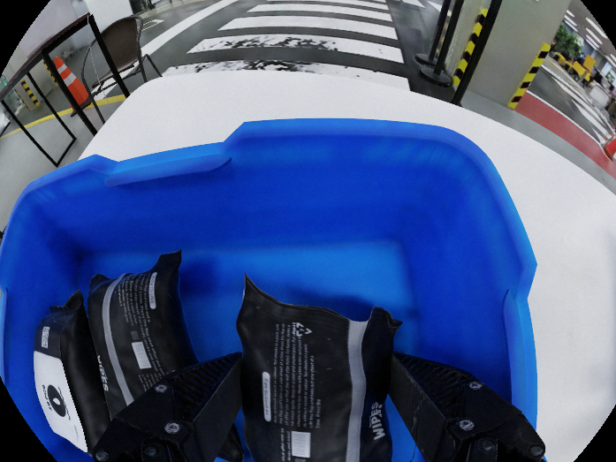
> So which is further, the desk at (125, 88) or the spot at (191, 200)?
The desk at (125, 88) is further.
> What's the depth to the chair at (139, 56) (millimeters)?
Its depth is about 1019 millimetres.
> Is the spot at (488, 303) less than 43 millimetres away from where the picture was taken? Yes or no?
no
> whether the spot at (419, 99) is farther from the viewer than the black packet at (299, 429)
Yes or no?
yes
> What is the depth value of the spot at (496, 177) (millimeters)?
Approximately 81 millimetres.
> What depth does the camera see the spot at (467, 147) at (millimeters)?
Maybe 88 millimetres.
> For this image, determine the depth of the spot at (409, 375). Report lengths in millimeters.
Close to 80 millimetres.
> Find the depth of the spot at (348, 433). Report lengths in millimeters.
About 76 millimetres from the camera.
